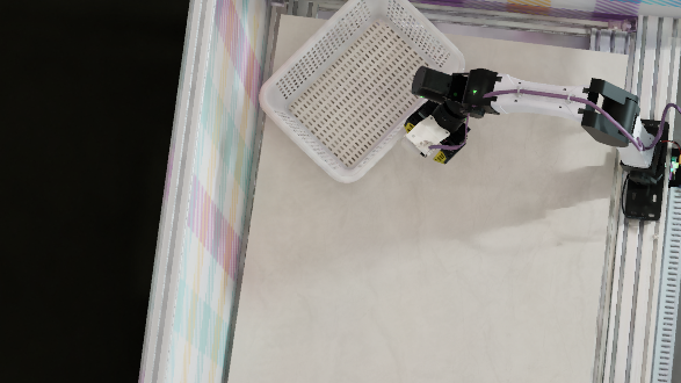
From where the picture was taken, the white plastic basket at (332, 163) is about 4.0 metres away.
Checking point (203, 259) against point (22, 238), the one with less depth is point (203, 259).
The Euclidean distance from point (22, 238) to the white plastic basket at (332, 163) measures 1.1 metres.
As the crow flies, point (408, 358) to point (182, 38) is 1.3 metres.
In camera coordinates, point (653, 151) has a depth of 3.8 metres.
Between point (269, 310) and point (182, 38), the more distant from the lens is point (182, 38).
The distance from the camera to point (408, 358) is 4.0 metres.
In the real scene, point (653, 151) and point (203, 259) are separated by 0.9 metres, point to point.
